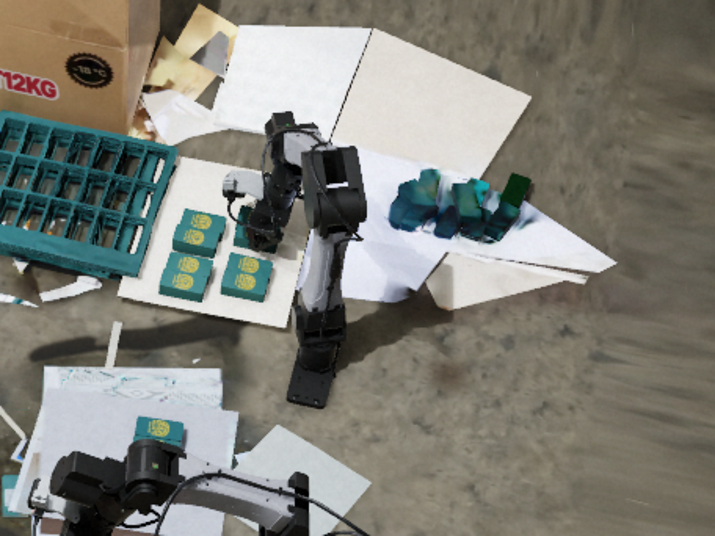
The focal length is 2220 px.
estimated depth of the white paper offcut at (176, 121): 4.22 m
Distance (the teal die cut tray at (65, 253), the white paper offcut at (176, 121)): 0.43 m
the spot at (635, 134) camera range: 4.34 m
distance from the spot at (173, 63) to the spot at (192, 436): 0.89 m
